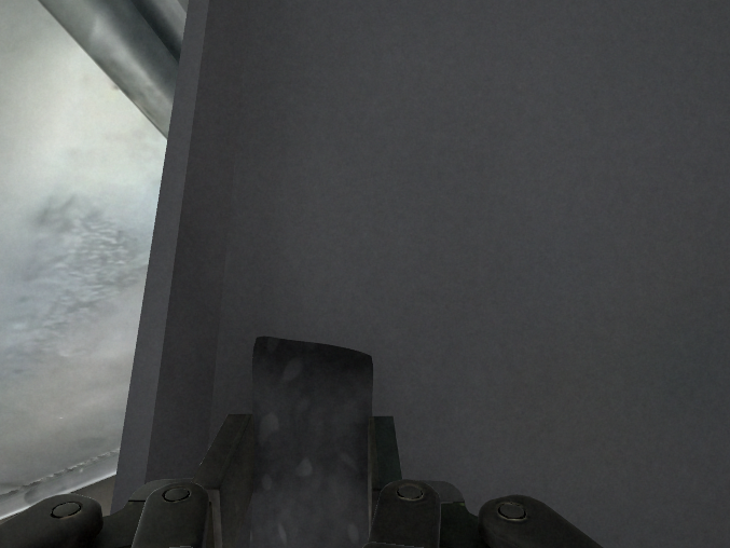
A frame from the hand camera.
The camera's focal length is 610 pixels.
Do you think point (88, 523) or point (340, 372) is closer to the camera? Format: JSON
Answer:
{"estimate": "point (88, 523)"}
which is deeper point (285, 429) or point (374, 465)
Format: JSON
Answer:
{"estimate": "point (285, 429)"}
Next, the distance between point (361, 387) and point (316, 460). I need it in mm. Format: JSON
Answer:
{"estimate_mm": 22}
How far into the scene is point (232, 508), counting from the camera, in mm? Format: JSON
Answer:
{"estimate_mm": 135}
